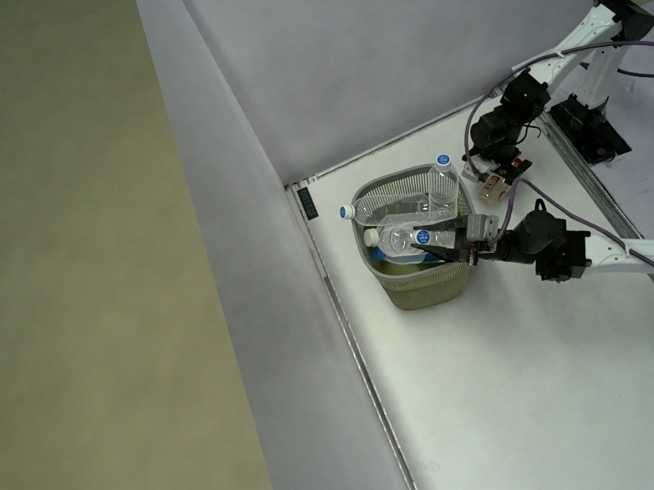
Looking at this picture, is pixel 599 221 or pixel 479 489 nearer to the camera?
pixel 479 489

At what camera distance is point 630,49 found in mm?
1502

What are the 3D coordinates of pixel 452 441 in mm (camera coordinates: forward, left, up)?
(1203, -287, -450)

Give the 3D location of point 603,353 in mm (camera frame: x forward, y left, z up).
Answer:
(1206, -633, -248)

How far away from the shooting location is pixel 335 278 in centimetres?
142.9

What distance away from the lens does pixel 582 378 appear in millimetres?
1195

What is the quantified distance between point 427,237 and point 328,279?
21.12 inches

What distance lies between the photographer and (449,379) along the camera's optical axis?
1.258m

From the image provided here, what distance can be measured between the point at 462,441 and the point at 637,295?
1.758 ft

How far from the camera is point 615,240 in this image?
87.9cm

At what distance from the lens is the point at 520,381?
1.221 m

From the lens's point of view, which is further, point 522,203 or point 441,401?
point 522,203

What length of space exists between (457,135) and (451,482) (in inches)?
36.19

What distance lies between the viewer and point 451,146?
1511mm

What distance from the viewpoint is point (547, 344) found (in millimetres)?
1241

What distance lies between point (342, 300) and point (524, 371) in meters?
0.479

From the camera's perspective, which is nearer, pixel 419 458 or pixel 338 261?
pixel 419 458
